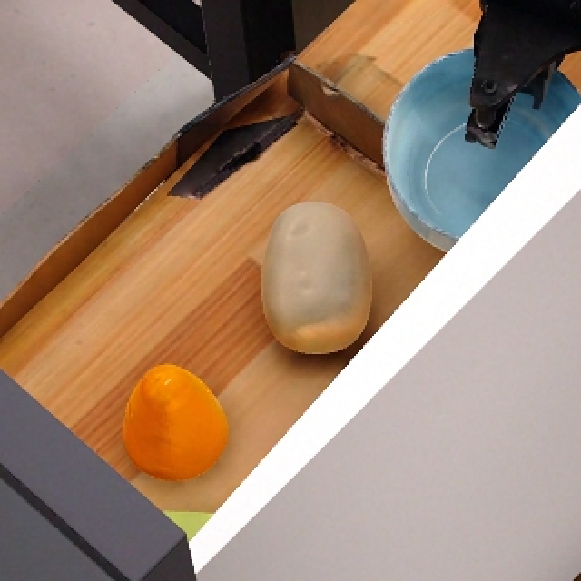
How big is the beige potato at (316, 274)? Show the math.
True span ≈ 5.5 cm
Endpoints: (316, 201), (316, 354)
Span in the image = 354 - 201 = 153 px
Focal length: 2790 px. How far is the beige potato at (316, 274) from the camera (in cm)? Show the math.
Distance = focal length · true span / span in the image = 2790 · 5.5 / 153 = 100.3 cm
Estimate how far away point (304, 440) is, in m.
0.564
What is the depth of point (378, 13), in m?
1.075
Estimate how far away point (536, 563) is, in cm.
77.8
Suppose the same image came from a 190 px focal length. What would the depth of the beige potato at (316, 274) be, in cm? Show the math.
Distance = focal length · true span / span in the image = 190 · 5.5 / 153 = 6.8 cm
